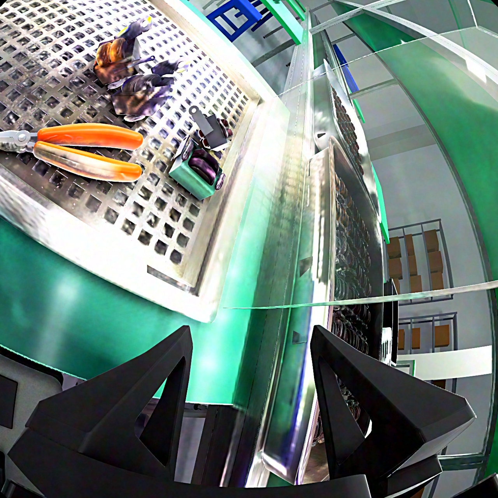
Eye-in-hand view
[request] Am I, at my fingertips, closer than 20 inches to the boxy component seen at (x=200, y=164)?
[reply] yes
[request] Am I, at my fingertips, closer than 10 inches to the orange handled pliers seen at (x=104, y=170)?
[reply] yes
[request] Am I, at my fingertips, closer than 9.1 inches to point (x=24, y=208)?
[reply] yes
